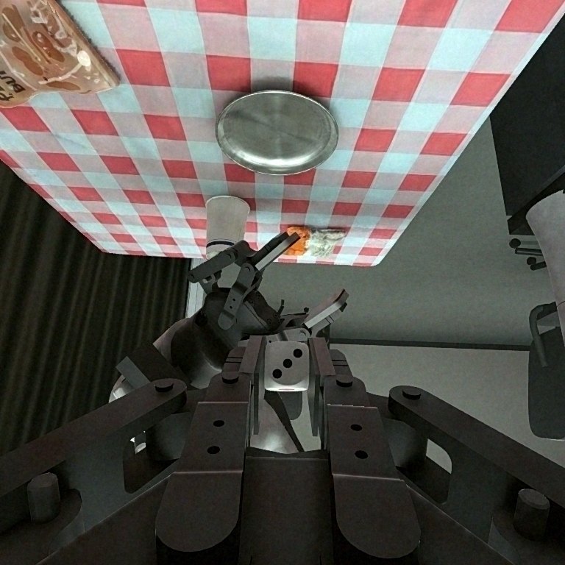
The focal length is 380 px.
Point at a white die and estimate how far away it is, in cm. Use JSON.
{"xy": [295, 376], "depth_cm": 14.3}
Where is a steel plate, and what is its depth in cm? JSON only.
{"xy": [260, 129], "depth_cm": 43.5}
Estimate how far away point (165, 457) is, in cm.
10.6
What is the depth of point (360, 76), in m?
0.36
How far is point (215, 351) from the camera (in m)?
0.34
